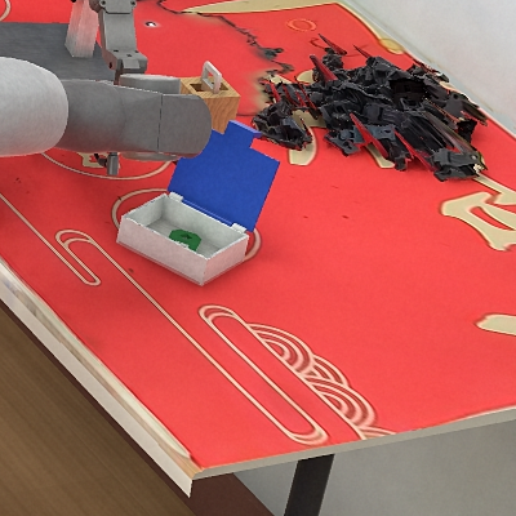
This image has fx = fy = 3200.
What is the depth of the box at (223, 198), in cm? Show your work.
Actual size ≈ 14.7 cm
Endpoints: (157, 263), (266, 156)
Size in pixels = sqrt((266 - 157)^2 + (263 - 156)^2) = 153 px
Depth = focal length * actual size / size in pixels = 3200 * 14.7 / 153 = 307.5 cm
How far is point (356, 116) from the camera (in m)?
3.343
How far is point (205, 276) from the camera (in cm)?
301.8
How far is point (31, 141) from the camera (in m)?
2.787
